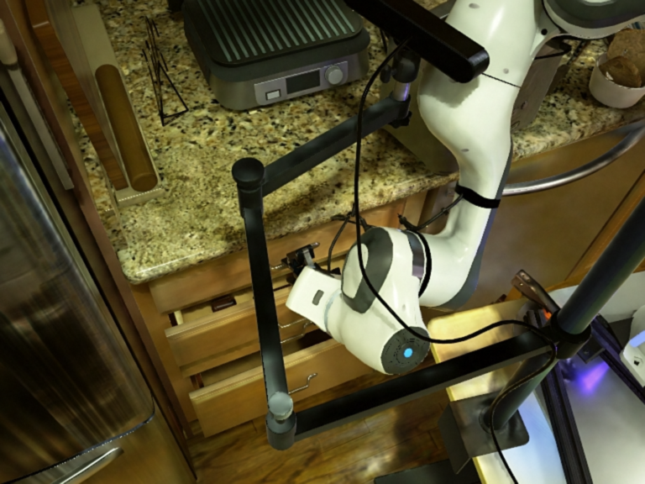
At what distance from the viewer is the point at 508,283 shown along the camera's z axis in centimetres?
166.6

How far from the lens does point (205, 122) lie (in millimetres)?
1070

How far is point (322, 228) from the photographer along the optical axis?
105.9cm

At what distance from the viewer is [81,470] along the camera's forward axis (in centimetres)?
99.3

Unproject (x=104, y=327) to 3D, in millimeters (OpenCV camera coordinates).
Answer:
(-265, 104, 742)

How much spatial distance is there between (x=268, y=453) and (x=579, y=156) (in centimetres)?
107.8

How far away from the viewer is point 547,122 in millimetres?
1107

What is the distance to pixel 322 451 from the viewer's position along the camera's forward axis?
1656mm

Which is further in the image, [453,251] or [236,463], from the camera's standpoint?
[236,463]

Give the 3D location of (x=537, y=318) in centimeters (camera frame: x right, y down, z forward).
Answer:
(31.4, 11.3, 89.5)

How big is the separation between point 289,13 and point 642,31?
626mm

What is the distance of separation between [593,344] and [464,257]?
25.6cm

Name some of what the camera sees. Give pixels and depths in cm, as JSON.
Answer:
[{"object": "wire rack", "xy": [161, 112], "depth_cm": 107.4}, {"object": "black kitchen appliance", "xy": [259, 89], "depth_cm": 104.8}, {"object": "rolling pin", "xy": [120, 120], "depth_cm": 97.9}, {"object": "white bowl", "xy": [618, 92], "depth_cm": 109.5}, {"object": "brown wooden cutting board", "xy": [76, 76], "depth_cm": 76.3}]

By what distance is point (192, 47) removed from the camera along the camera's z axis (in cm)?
113.8

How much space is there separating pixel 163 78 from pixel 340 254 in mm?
468

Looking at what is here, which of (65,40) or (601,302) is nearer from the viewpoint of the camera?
(601,302)

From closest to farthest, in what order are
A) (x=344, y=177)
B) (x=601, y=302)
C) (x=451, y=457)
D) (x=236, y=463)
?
(x=601, y=302) → (x=451, y=457) → (x=344, y=177) → (x=236, y=463)

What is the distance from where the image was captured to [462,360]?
570mm
